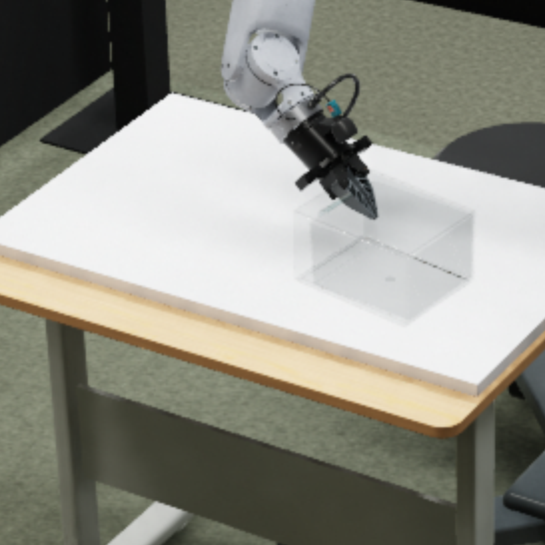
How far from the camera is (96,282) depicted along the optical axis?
163.76 inches

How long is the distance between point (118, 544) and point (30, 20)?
1.459 m

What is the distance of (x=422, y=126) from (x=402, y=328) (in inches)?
79.40

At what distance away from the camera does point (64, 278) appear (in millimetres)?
4179

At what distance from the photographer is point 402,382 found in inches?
154.27

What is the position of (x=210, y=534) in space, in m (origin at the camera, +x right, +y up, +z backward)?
(-0.098, -0.415, -4.799)

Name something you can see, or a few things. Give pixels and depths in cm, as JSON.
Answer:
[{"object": "clear plastic box", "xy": [392, 278], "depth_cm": 396.6}]

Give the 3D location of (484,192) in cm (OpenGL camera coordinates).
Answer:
(30.1, 11.4, -430.8)

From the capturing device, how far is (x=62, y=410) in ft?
14.575

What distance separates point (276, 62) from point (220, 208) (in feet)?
0.854

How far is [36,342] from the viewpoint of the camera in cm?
532.0

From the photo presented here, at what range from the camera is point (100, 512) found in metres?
4.862

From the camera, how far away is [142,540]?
15.491 feet

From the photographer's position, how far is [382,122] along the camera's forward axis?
5997 millimetres

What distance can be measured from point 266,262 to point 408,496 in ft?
1.238
